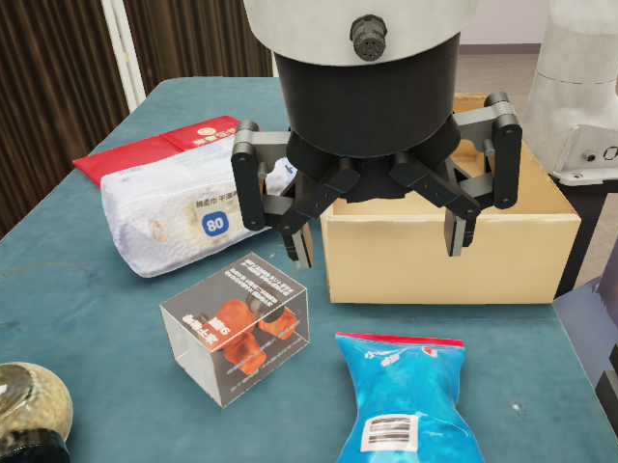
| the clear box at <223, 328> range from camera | 16.5 inches |
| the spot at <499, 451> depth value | 15.6 inches |
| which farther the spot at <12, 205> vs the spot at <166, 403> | the spot at <12, 205> |
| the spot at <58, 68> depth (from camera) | 46.8 inches |
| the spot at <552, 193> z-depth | 20.9 inches |
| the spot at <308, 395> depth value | 17.7 inches |
